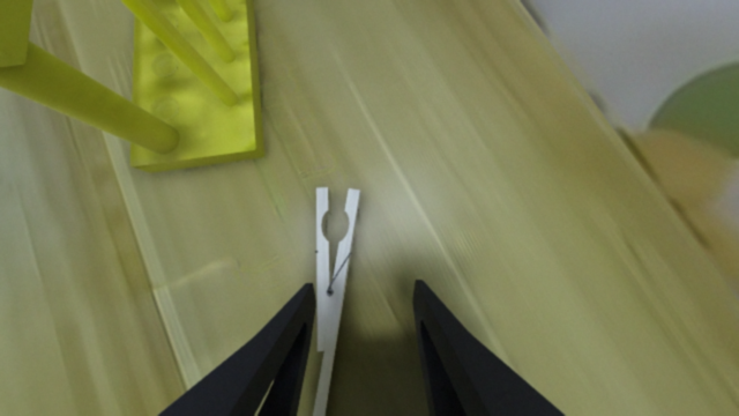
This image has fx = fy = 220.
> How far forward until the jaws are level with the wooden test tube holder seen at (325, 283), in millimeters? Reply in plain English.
The approach-axis offset between the TCP and the wooden test tube holder seen at (325, 283) is 21mm.
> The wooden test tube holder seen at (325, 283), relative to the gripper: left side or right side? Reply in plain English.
Horizontally, the wooden test tube holder seen at (325, 283) is offset from the gripper to the left.
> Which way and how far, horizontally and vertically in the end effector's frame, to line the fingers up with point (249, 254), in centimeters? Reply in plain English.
To center point (249, 254) on the tool axis, the gripper moves 7.2cm to the left and 1.3cm down.
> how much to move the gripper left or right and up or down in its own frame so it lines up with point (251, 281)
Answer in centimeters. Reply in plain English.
The in-plane displacement from the gripper axis to point (251, 281) amounts to 7.0cm to the left and 2.6cm down.
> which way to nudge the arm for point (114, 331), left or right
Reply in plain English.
To center on point (114, 331), the arm must translate left.
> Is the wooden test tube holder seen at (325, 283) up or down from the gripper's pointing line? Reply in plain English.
In gripper coordinates, pointing straight at the wooden test tube holder seen at (325, 283) requires the gripper to move down.
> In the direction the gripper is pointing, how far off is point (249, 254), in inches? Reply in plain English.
The axial distance from the jaws to point (249, 254) is 1.5in.
